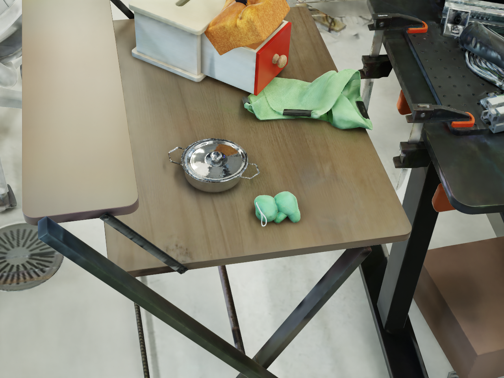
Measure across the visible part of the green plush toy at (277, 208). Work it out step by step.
True size: about 6.3 cm
Edge pixels: (255, 211), (297, 206)
Size in the image = sqrt((297 - 255)^2 + (211 - 206)^2) = 42 px
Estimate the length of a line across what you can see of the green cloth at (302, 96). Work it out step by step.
True size: about 19.6 cm
Edge pixels: (249, 95), (362, 99)
Size in the image = sqrt((362 - 249)^2 + (99 - 95)^2) = 113 px
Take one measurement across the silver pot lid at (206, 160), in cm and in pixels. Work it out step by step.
True size: about 9.9 cm
Edge pixels: (183, 160), (248, 160)
Size in the image = 248 - 183 = 65 px
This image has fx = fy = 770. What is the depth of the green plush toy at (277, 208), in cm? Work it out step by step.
Depth = focal length * true size / size in the image = 770 * 6.3 / 42 = 115.5 cm
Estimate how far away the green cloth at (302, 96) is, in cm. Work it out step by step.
Depth = focal length * true size / size in the image = 770 * 19.6 / 113 = 133.6 cm
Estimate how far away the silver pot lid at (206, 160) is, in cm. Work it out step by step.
Depth = focal length * true size / size in the image = 770 * 9.9 / 65 = 117.3 cm
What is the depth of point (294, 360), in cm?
181.2
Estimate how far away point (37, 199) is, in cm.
98.7
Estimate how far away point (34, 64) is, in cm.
118.7
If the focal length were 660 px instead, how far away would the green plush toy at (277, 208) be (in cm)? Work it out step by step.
Depth = focal length * true size / size in the image = 660 * 6.3 / 42 = 99.0 cm
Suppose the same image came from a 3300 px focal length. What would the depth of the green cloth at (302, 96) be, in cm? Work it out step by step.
Depth = focal length * true size / size in the image = 3300 * 19.6 / 113 = 572.4 cm
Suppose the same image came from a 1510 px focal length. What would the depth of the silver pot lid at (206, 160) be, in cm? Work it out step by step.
Depth = focal length * true size / size in the image = 1510 * 9.9 / 65 = 230.0 cm
